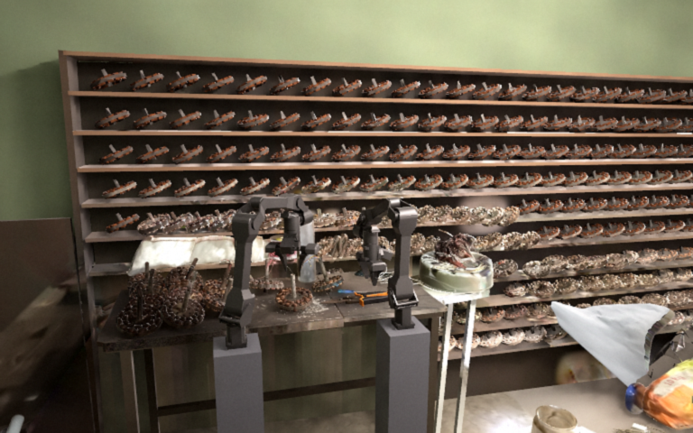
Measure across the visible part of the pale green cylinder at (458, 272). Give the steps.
Physical span ≈ 30.4 cm
Endpoints: (419, 271), (493, 273)
Span in the image = √((493 − 419)² + (273 − 271)²) = 74 px
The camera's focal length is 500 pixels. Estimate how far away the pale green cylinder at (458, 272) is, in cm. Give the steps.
Distance from the camera = focal length × physical span / span in the image = 500 × 30.4 / 74 = 205.4 cm
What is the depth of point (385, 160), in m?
2.332
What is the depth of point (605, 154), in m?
2.491
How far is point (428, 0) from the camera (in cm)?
229.4
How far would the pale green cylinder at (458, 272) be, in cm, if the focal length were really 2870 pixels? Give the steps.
Distance from the camera = focal length × physical span / span in the image = 2870 × 30.4 / 74 = 1179.0 cm
